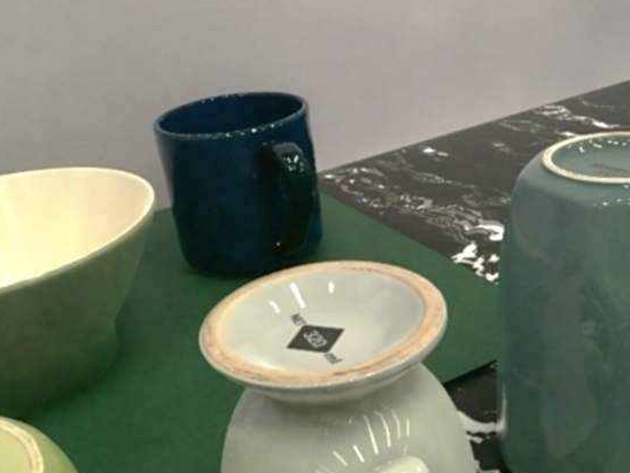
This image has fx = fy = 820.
Q: What distance is the light grey mug at pixel [354, 468] from the camera at, in centimetres? Use a full sentence.
A: From the lens, the light grey mug at pixel [354, 468] is about 20.5 centimetres away.
Q: how wide the dark blue mug at pixel [265, 181] is, in centimetres? Use a full sentence.
A: The dark blue mug at pixel [265, 181] has a width of 8.5 centimetres.
Q: Which is closest to the camera between the dark blue mug at pixel [265, 181] and the grey mug at pixel [591, 418]? Use a full sentence.
A: Of the dark blue mug at pixel [265, 181] and the grey mug at pixel [591, 418], the lower depth value goes to the grey mug.
